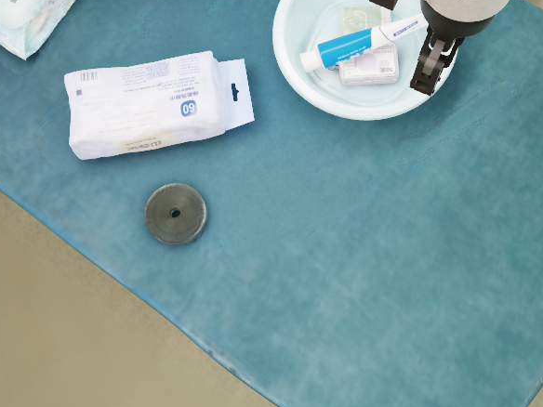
How far does the camera sit from the black round disc at (190, 198)? No need to be exact. Reply in plain English.
Answer: The camera sees the black round disc at (190, 198) at a depth of 45 in.
Camera distance of pixel (199, 39)? No need to be exact. Reply in plain English.
Answer: From the lens, pixel (199, 39) is about 49 in away.
distance from camera to pixel (243, 225)? No need to be exact. Reply in plain English.
Answer: The camera sees pixel (243, 225) at a depth of 46 in.
Measure the straight-line distance from pixel (94, 50) to pixel (199, 39). No need to be exact. Reply in plain English.
Answer: Pixel (94, 50) and pixel (199, 39) sit about 6 in from each other.
